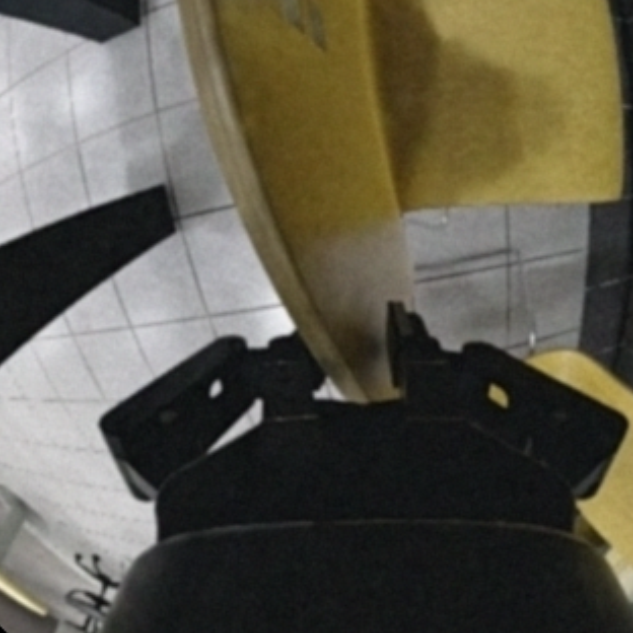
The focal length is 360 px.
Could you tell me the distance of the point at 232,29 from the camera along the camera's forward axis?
0.061 m

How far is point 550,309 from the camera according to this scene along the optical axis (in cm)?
99.6

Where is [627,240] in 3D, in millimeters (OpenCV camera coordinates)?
(1030, -217, 864)

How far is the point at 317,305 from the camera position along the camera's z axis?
97mm

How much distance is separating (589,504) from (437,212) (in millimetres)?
821

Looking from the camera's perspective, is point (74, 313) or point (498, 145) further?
point (74, 313)

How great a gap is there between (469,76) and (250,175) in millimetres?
460

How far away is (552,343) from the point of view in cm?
105.8

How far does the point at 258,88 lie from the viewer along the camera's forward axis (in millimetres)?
75

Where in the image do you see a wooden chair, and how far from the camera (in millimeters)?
(313, 155), 113 millimeters

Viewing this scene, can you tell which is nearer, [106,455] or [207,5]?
[207,5]

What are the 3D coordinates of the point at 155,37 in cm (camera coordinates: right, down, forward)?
(-47.2, -70.3, 69.7)

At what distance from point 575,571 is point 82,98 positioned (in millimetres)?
1223

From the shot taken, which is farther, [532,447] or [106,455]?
[106,455]

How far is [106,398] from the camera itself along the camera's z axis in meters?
1.275

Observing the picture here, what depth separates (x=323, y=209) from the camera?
4.57 inches

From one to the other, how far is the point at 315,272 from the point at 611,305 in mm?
1357

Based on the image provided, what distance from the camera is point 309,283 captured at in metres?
0.094
